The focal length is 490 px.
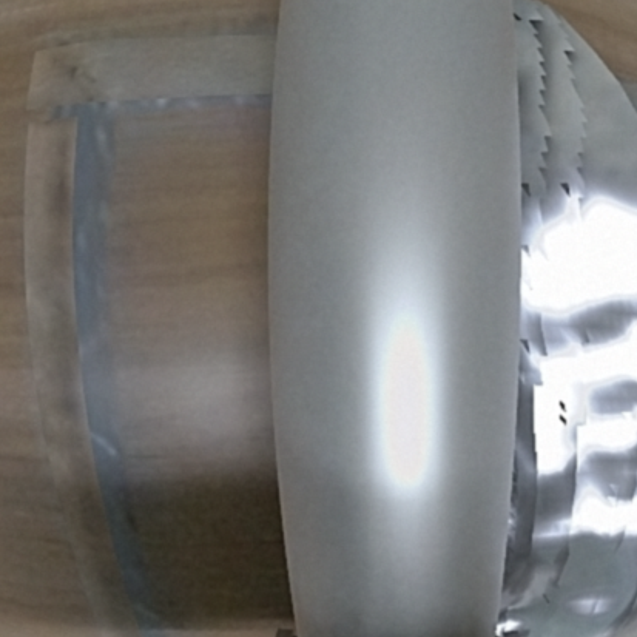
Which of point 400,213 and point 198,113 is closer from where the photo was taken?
point 400,213

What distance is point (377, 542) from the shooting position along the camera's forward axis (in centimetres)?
6.5

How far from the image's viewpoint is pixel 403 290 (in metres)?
0.060

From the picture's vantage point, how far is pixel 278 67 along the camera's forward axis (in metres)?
0.070

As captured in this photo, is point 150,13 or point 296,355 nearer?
point 296,355

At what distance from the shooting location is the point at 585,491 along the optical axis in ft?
0.344

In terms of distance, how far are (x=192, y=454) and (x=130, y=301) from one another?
0.040 m

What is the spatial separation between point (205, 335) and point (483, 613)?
0.273ft

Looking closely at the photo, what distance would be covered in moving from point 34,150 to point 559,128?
12.6 cm

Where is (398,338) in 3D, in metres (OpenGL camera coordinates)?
(0.010, -0.003, -0.061)

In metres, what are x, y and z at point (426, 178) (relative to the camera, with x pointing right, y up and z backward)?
(0.013, 0.018, -0.058)

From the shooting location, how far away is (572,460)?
10.4cm

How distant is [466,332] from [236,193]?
69 mm

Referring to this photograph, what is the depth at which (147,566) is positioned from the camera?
119mm

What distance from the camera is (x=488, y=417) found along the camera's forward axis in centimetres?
6.5

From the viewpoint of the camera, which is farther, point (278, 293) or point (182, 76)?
point (182, 76)

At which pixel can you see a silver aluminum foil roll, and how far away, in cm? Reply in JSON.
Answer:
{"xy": [417, 224], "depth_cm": 5.9}

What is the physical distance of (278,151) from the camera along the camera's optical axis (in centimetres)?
7.0
